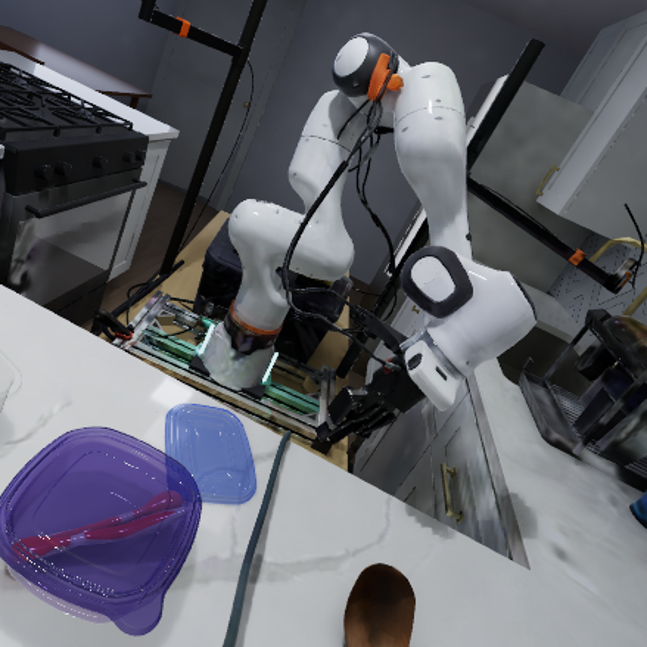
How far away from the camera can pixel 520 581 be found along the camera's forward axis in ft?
2.400

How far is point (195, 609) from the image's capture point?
18.75 inches

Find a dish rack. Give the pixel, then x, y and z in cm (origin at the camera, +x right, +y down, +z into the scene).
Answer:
(603, 441), at (57.8, 23.9, 112.4)

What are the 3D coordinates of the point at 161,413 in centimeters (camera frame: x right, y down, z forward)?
(-22.5, 12.2, 65.6)

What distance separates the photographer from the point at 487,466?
1.042 metres

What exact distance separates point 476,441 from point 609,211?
144.5 centimetres

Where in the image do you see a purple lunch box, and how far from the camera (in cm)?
(52, 602), 40.2 cm

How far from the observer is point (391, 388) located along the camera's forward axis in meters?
0.702

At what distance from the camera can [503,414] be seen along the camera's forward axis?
1151 mm

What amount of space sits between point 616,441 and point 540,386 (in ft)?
0.900

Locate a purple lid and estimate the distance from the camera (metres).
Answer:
[80,543], 0.414 metres

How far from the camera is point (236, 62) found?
1.066 metres

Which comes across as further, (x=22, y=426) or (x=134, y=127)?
(x=134, y=127)

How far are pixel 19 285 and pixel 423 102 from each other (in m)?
1.354

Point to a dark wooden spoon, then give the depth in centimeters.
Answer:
(389, 616), 54.2 centimeters

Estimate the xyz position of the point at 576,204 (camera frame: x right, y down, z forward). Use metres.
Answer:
(1.026, -0.502, 2.085)

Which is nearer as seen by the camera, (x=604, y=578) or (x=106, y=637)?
(x=106, y=637)

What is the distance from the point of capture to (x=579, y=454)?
1122 mm

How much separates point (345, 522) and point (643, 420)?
2.322ft

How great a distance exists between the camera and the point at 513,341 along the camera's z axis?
66.4 cm

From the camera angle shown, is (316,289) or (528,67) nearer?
(316,289)
